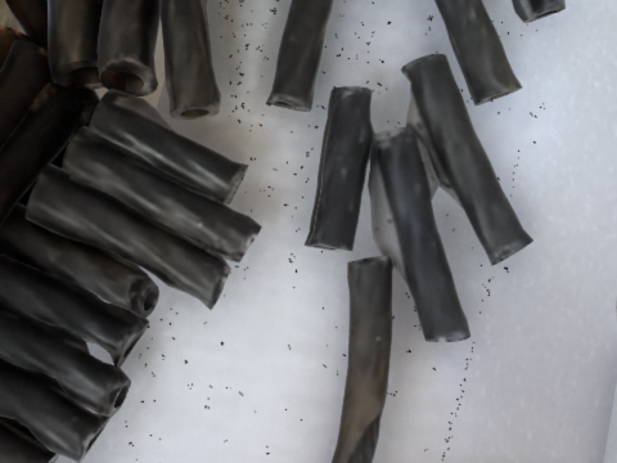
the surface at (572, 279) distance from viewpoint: 23.4cm.
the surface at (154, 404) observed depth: 21.6cm.
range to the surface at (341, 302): 22.5cm.
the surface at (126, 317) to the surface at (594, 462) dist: 12.7cm.
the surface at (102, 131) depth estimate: 21.4cm.
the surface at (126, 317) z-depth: 20.8cm.
